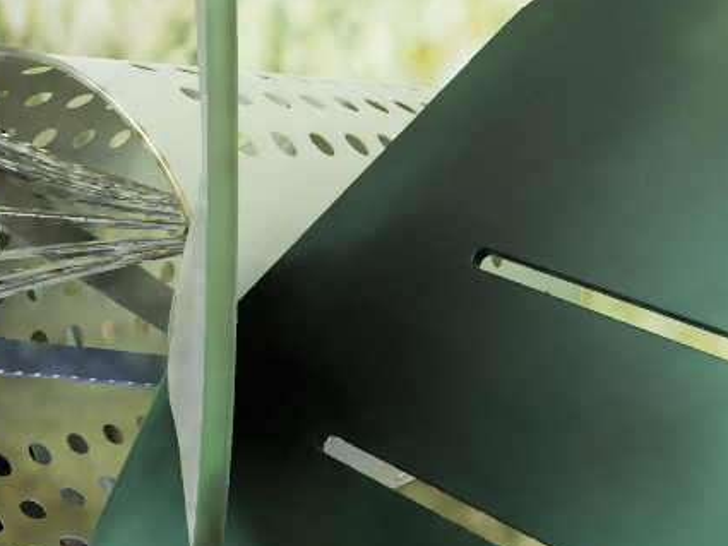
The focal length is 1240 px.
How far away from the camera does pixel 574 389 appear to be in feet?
0.572

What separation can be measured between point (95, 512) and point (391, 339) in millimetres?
153

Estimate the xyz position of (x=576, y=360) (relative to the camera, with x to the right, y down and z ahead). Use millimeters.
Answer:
(29, 12, 176)

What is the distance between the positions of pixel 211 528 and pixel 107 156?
242 millimetres

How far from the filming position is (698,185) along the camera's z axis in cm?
17.8

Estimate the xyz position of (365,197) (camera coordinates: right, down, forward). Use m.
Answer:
(0.000, -0.013, 0.212)

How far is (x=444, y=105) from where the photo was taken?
211mm

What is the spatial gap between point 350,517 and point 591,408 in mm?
39

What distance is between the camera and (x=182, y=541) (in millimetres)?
202

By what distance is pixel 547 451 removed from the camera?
173 millimetres

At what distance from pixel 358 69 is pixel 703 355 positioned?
25.6 cm

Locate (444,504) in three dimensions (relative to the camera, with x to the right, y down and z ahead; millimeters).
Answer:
(25, 74, 404)

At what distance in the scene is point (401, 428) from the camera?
18.7 cm

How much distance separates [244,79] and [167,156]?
0.065 metres

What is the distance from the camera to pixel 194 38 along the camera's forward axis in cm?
43.8

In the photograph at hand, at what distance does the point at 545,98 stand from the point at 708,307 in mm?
47

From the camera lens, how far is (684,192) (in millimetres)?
178

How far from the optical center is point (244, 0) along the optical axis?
426 millimetres
